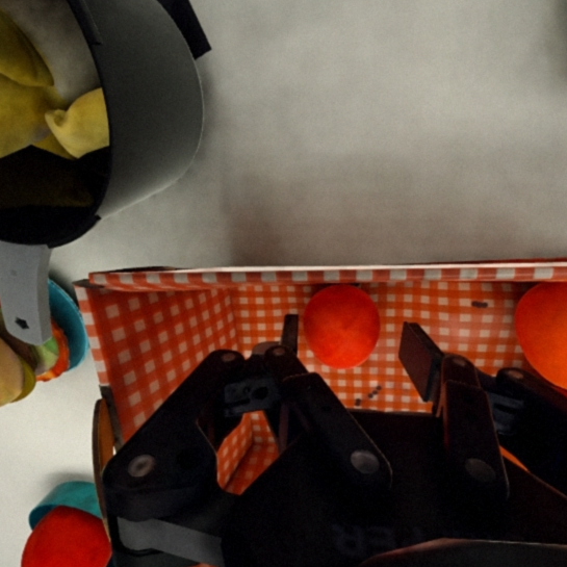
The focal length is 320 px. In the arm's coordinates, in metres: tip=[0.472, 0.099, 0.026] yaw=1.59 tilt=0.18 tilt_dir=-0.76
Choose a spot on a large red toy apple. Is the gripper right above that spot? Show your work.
Large red toy apple: at (67, 553)
Where the gripper would land: (347, 305)
Offset right in the picture: about -0.215 m
Offset up in the picture: about -0.263 m
Picture right, in the arm's axes = (cos(yaw), sin(yaw)) = (cos(1.59), sin(1.59)) = (-0.019, 1.000)
Picture up, in the arm's axes = (-sin(yaw), cos(yaw)) = (-1.000, -0.019)
Move = offset right * picture right + offset up * picture up = -0.215 * (-0.019, 1.000) + (-0.263) * (-1.000, -0.019) = (0.267, -0.210) m
Goal = tip + move = (0.472, 0.099) + (0.267, -0.210) = (0.739, -0.111) m
Distance to move = sqrt(0.267^2 + (-0.210)^2) = 0.340 m
Lined up (within 0.02 m)? 0.340 >= 0.02, so no
